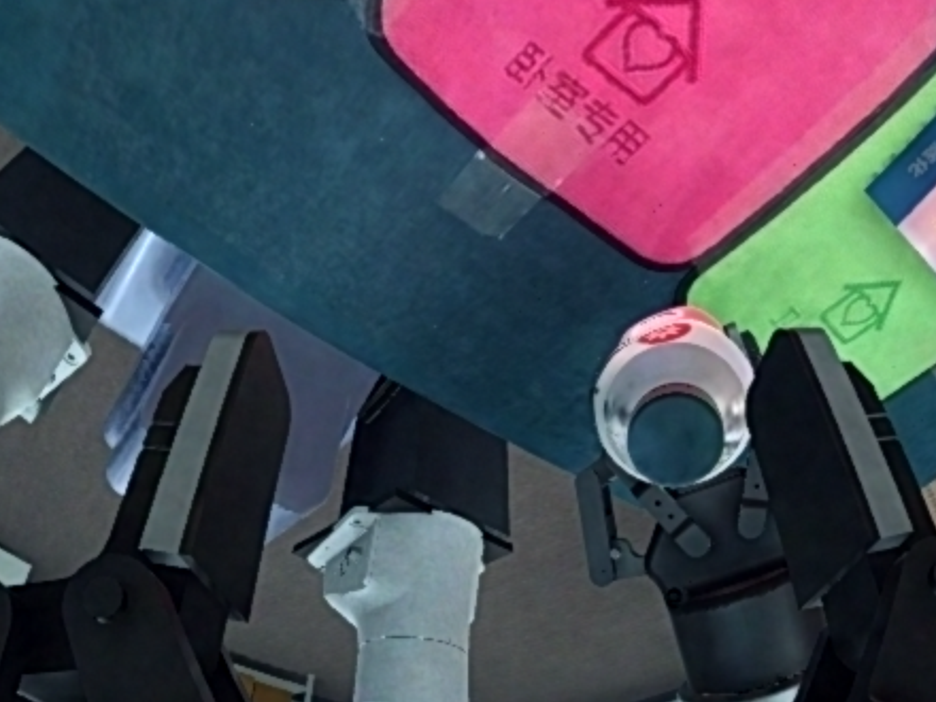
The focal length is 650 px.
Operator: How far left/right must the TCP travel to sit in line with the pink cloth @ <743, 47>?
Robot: The arm's lateral step to align the jaws with the pink cloth @ <743, 47> is 14.9 cm to the right.
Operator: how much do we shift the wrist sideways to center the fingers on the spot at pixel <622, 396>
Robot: Relative to the jaws, the side-to-side position of the spot at pixel <622, 396> is 4.3 cm to the right.
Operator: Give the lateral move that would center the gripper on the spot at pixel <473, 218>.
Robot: The side offset from the fingertips to the spot at pixel <473, 218> works out to 1.3 cm to the left.
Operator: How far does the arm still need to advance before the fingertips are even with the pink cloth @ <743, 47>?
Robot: Ignoring sideways offset, the pink cloth @ <743, 47> is ahead of the fingertips along the gripper's axis by 28.7 cm.
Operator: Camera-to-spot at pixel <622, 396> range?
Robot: The z-distance from the camera to the spot at pixel <622, 396> is 22.4 cm.
